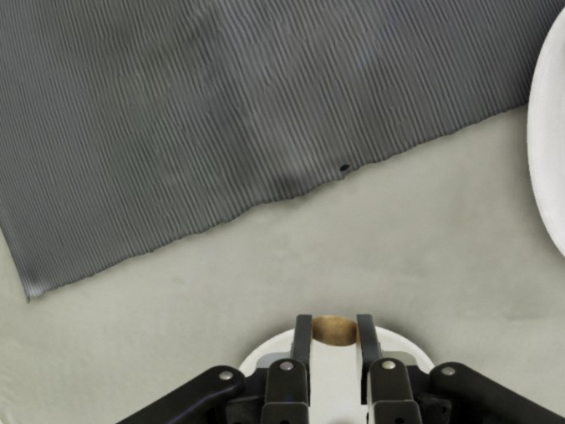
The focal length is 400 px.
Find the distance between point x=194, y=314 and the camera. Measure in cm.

Close to 24.3 centimeters.

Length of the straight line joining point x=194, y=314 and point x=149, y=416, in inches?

It comes to 5.9 inches.

